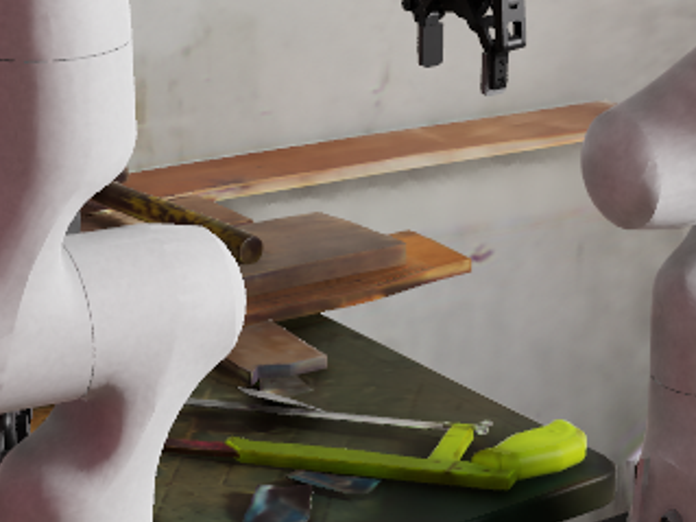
Of the two, the hacksaw located at x=526, y=453 and the spot at pixel x=313, y=202, the farther is the spot at pixel x=313, y=202.
Measured from the camera, the long wooden plank located at x=345, y=156 is 3.54 metres away.
From the wide wooden plank located at x=304, y=261 to the spot at pixel x=509, y=7 it is 0.47 metres.
For the spot at pixel x=114, y=241 versus the wide wooden plank located at x=304, y=261, closer to the camera is the spot at pixel x=114, y=241.
From where the picture was taken, the spot at pixel x=308, y=326 is about 3.15 metres away.
